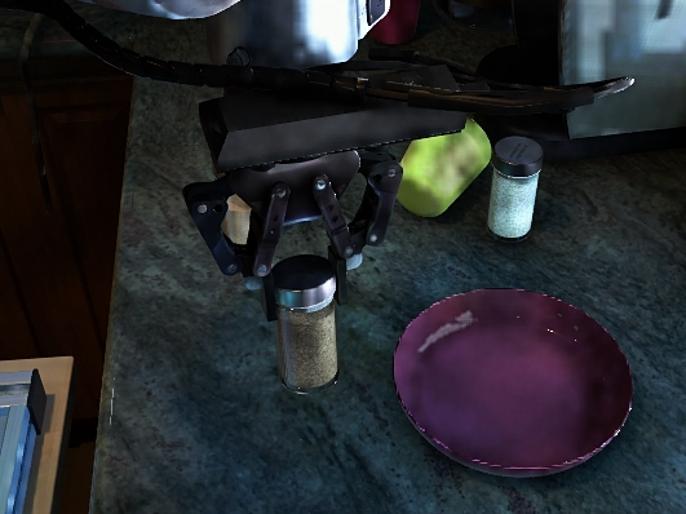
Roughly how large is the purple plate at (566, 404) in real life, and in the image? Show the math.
True size ≈ 18.3 cm
Edge pixels: (394, 382), (633, 382)
Size in pixels = 633 - 394 = 239 px
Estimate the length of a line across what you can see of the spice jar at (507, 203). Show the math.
True size ≈ 4.3 cm
Edge pixels: (488, 201), (536, 207)
Size in pixels = sqrt((536 - 488)^2 + (207 - 201)^2) = 48 px
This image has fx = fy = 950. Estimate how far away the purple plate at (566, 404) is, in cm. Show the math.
Distance from the camera = focal length * true size / size in pixels = 950 * 18.3 / 239 = 72.7 cm
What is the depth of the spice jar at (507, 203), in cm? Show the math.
Distance from the camera = focal length * true size / size in pixels = 950 * 4.3 / 48 = 85.1 cm
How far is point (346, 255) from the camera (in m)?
0.621
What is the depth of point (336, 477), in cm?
68.8
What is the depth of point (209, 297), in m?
0.828
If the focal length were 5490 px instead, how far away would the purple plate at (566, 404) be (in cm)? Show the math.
Distance from the camera = focal length * true size / size in pixels = 5490 * 18.3 / 239 = 420.4 cm
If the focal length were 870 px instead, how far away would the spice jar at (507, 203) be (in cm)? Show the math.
Distance from the camera = focal length * true size / size in pixels = 870 * 4.3 / 48 = 77.9 cm
